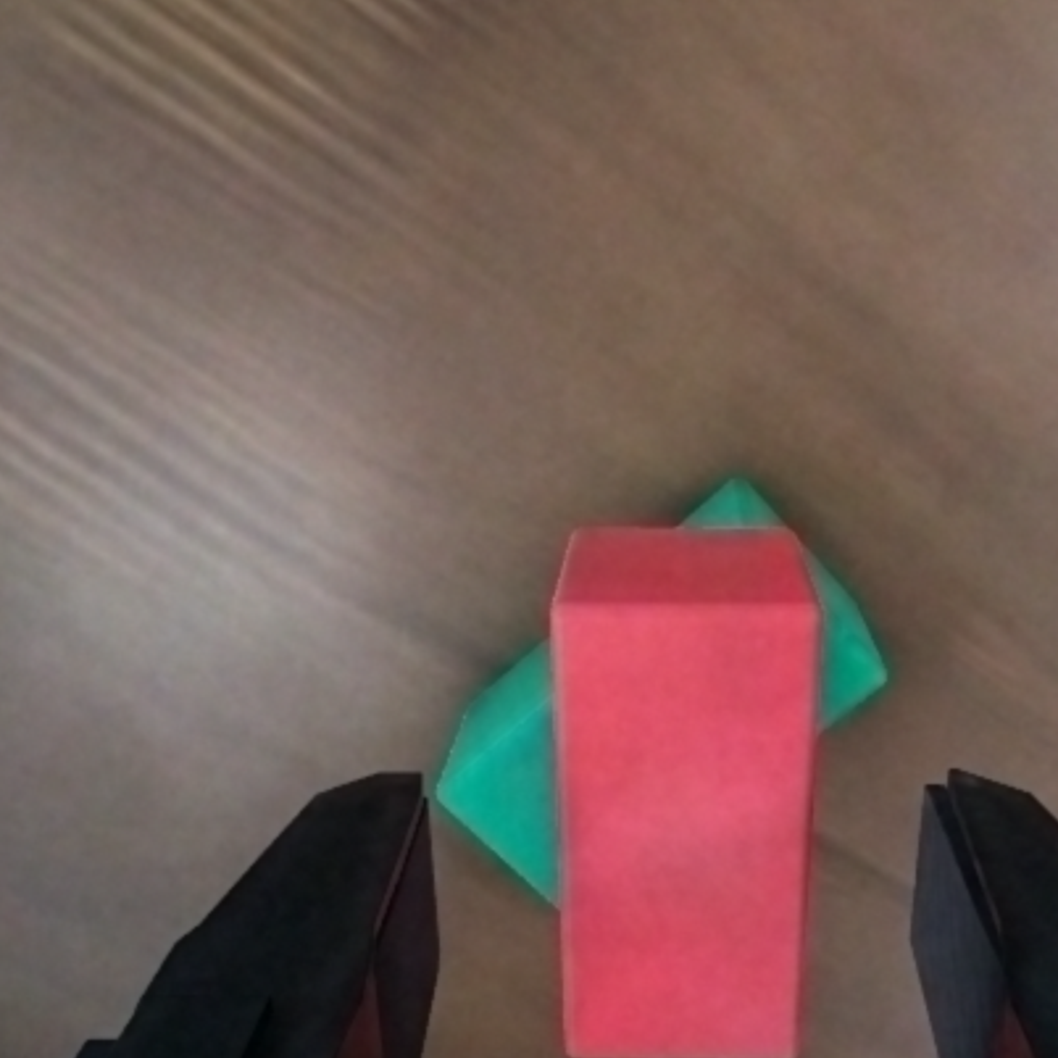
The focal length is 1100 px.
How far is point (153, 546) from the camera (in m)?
0.177
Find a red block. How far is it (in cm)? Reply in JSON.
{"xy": [711, 906], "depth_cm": 12.9}
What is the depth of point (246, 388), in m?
0.168
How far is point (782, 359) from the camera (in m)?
0.166
